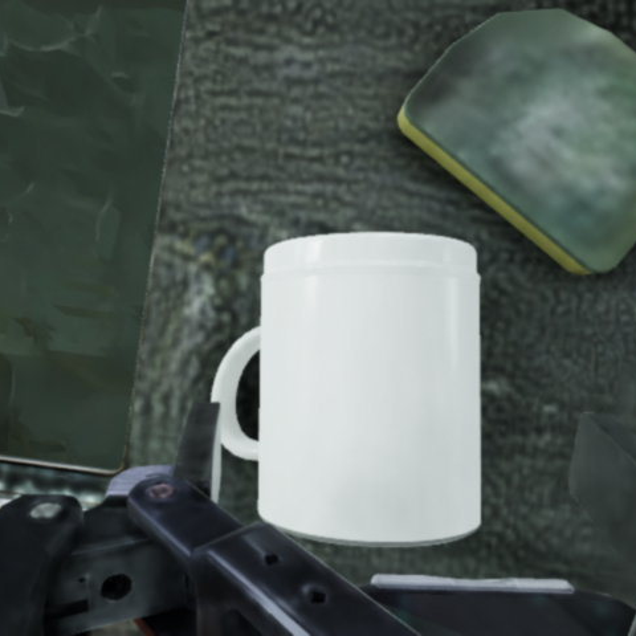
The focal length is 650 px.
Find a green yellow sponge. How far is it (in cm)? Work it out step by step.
Position in the image: (555, 100)
Endpoints: (490, 206), (625, 45)
Apparent span = √((625 - 490)² + (206 - 45)²) = 210 px
Physical span ≈ 7.2 cm
Depth = focal length × physical span / apparent span = 650 × 7.2 / 210 = 22.3 cm
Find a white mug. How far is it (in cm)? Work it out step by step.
Position in the image: (410, 339)
Endpoints: (345, 233), (345, 544)
Apparent span = 544 - 233 = 311 px
Physical span ≈ 8.4 cm
Depth = focal length × physical span / apparent span = 650 × 8.4 / 311 = 17.6 cm
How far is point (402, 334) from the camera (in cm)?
17.5
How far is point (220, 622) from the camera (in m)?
0.091
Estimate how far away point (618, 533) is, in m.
0.136
